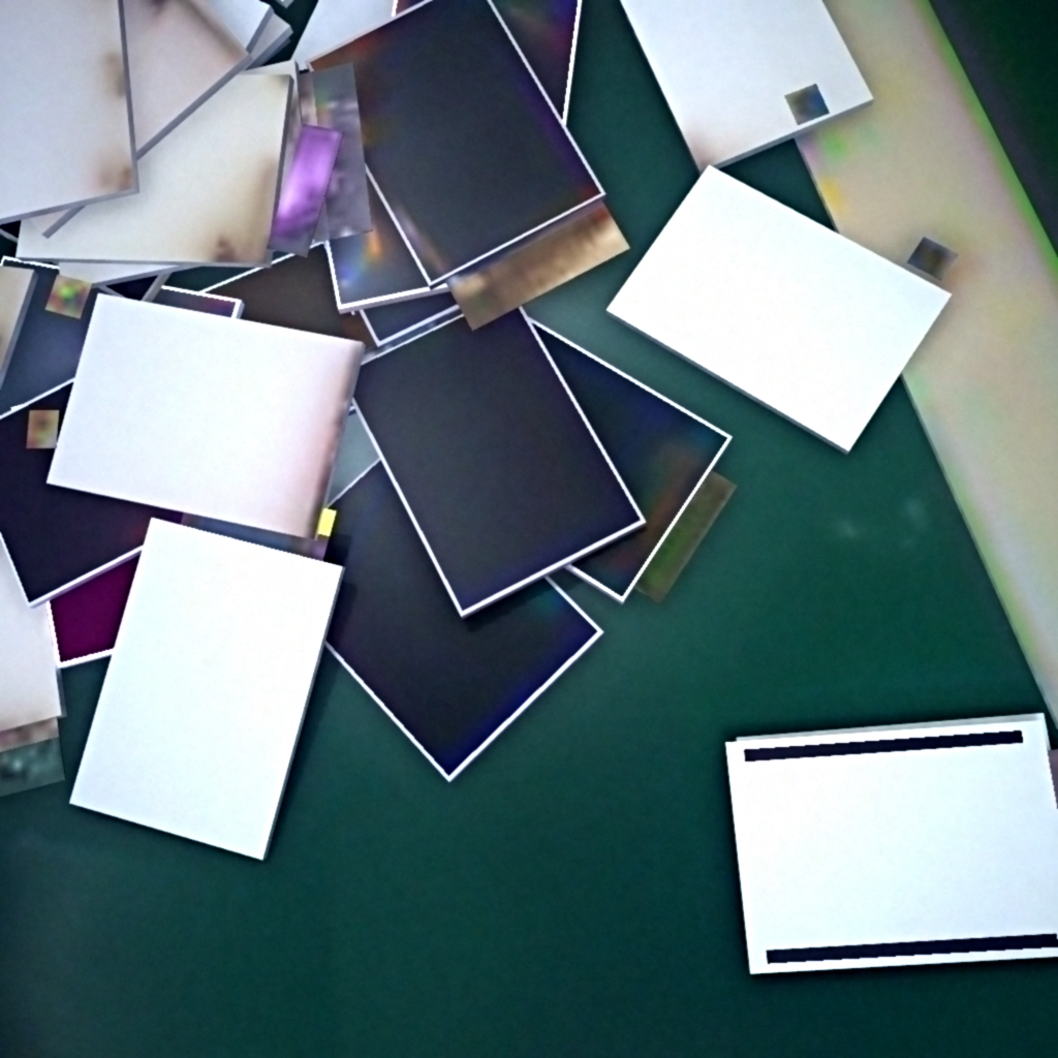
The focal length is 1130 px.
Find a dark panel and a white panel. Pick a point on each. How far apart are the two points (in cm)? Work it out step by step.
Dark panel: pixel (511, 165), depth ≈ 25.8 cm
White panel: pixel (250, 443), depth ≈ 24.5 cm
Difference in the image plane ≈ 8.6 cm
Depth difference = 25.8 − 24.5 = 1.3 cm
Total distance = √(difference in the image plane² + depth difference²) = √(8.6² + 1.3²) = 8.7 cm
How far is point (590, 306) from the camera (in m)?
0.26
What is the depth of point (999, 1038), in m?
0.22
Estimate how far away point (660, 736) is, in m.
0.24
